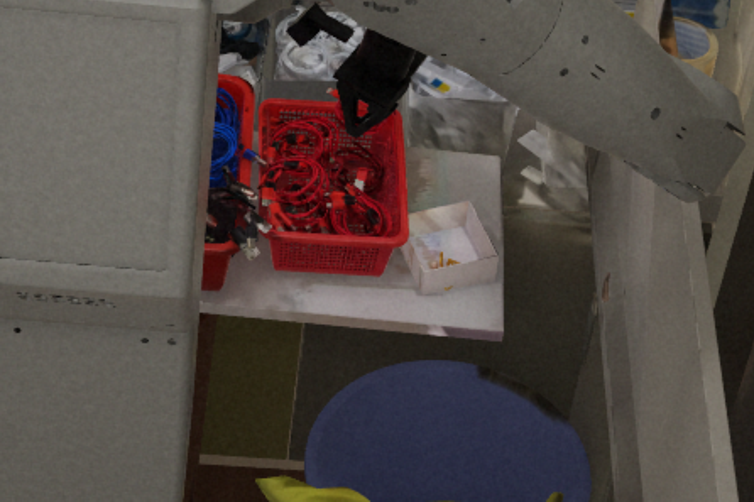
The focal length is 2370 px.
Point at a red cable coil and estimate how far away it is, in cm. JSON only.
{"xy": [269, 173], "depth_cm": 255.7}
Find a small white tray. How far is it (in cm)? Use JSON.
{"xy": [452, 223], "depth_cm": 264.5}
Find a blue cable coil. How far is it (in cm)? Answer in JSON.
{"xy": [229, 134], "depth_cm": 255.4}
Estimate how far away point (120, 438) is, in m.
2.055
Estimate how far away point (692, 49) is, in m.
2.901
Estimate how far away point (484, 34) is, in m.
1.788
